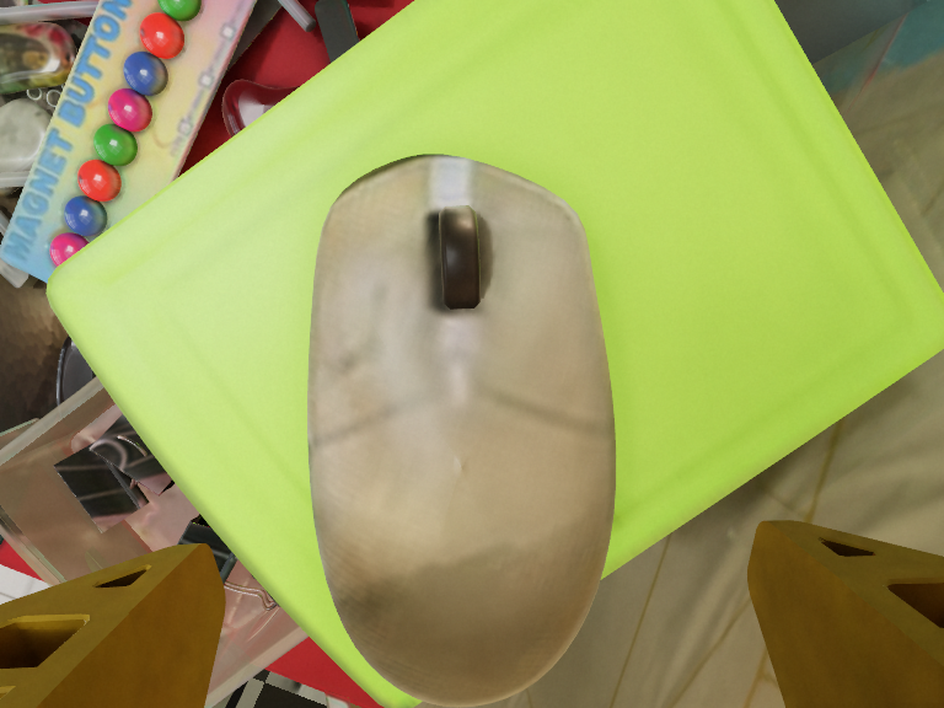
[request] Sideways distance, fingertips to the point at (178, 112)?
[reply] It comes to 5.8 in left.
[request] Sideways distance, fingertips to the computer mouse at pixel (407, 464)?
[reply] It comes to 0.5 in left.
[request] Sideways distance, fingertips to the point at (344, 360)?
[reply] It comes to 1.0 in left.
